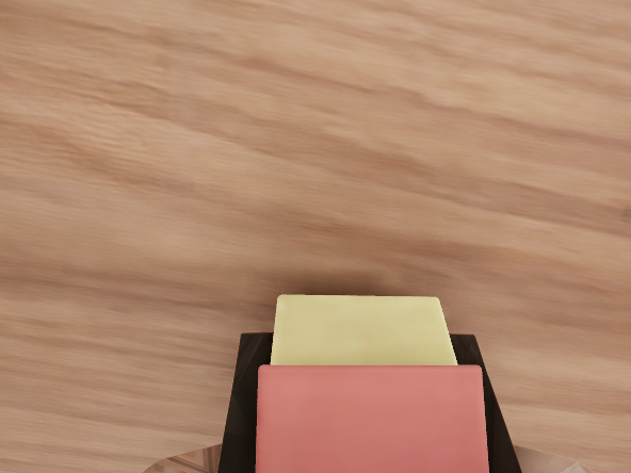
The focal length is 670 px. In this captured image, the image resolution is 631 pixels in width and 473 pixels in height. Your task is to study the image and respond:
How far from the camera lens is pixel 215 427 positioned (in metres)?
0.150

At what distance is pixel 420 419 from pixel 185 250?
0.206 feet

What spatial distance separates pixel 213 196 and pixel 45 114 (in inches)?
1.28

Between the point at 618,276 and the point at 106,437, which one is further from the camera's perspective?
the point at 106,437

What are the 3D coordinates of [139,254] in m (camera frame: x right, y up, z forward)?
(-0.034, -0.003, 0.130)

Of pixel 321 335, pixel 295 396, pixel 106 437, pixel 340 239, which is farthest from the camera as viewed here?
pixel 106 437

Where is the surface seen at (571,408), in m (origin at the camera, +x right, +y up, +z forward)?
(0.056, -0.038, 0.147)

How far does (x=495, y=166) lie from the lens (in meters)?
0.121

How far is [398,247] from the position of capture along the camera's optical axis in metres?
0.129

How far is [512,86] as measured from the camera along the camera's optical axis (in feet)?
0.376

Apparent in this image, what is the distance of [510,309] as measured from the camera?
13.5 cm

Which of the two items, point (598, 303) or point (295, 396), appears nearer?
point (295, 396)

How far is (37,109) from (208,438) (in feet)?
0.262

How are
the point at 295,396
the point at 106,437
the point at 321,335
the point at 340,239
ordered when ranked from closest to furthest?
the point at 295,396
the point at 321,335
the point at 340,239
the point at 106,437

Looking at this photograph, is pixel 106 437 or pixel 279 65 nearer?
pixel 279 65

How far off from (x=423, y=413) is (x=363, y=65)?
59 millimetres

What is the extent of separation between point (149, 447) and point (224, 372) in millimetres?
28

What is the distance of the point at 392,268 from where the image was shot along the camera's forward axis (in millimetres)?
131

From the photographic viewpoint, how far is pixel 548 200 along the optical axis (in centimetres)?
12.4

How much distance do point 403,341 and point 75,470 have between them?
9.5 centimetres

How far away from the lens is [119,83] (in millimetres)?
115

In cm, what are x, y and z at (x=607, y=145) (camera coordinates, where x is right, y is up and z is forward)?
(5.2, 1.6, 11.9)

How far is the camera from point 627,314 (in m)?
0.135
